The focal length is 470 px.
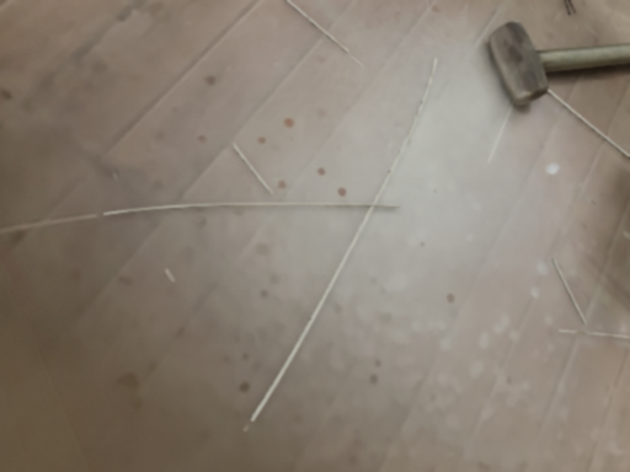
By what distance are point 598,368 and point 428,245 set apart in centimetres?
26.6

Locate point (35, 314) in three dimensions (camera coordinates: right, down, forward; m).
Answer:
(-0.226, 0.063, 0.384)

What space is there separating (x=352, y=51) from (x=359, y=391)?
373 mm

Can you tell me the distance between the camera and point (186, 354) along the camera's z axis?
0.416m

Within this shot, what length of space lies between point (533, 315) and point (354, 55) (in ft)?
1.199

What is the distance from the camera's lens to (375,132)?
1.746ft

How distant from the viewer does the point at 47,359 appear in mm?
380

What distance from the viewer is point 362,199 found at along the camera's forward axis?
508mm

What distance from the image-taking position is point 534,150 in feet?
1.999

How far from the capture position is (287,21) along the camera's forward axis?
522 mm

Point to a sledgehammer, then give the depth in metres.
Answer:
(521,79), 0.583 metres

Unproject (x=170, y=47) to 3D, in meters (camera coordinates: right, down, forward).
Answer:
(-0.143, -0.187, 0.470)

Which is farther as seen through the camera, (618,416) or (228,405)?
(618,416)

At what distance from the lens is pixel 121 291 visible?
409 mm

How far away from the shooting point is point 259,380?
0.433 m

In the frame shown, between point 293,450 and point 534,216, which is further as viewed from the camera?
point 534,216

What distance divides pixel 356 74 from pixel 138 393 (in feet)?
1.305

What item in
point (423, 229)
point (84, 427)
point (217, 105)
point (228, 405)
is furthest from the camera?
point (423, 229)
